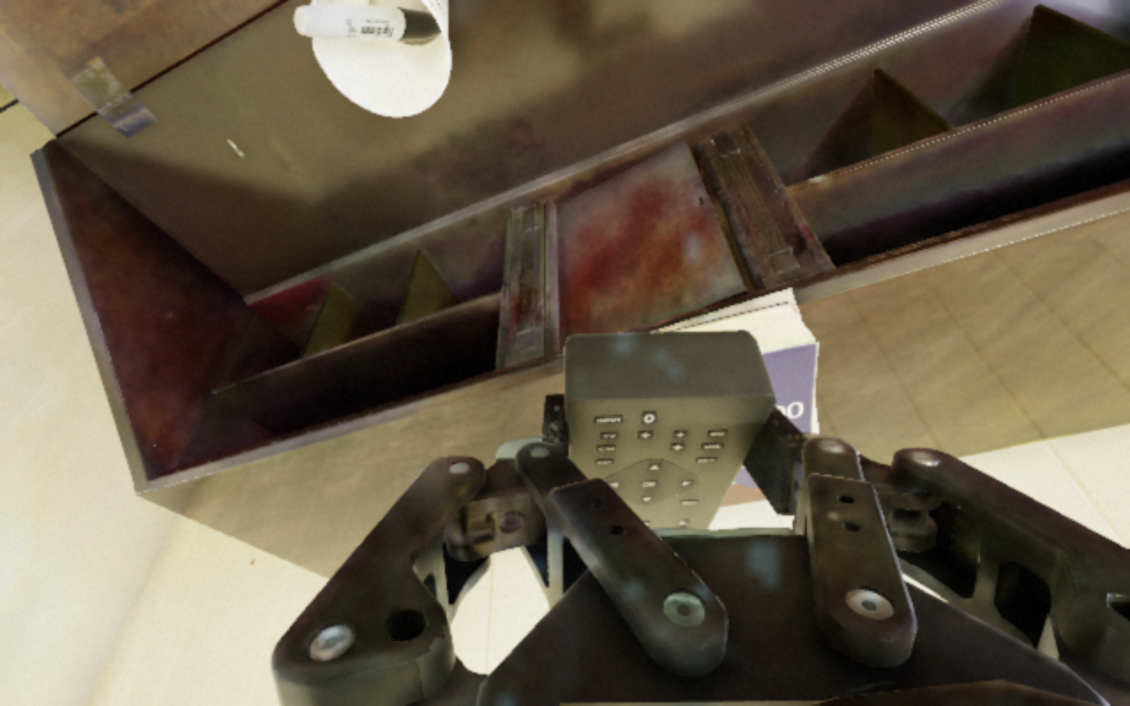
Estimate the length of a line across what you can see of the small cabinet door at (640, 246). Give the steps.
Actual size ≈ 14.7 cm
Edges: (558, 279), (718, 216)
Size in pixels = √((718 - 558)² + (279 - 216)²) = 172 px
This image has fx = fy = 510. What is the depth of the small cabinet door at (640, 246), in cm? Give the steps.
Distance from the camera = focal length × actual size / size in pixels = 510 × 14.7 / 172 = 43.6 cm
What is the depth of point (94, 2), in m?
0.41
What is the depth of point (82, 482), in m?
0.80
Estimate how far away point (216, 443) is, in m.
0.55
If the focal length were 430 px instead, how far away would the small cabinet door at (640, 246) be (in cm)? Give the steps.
Distance from the camera = focal length × actual size / size in pixels = 430 × 14.7 / 172 = 36.8 cm
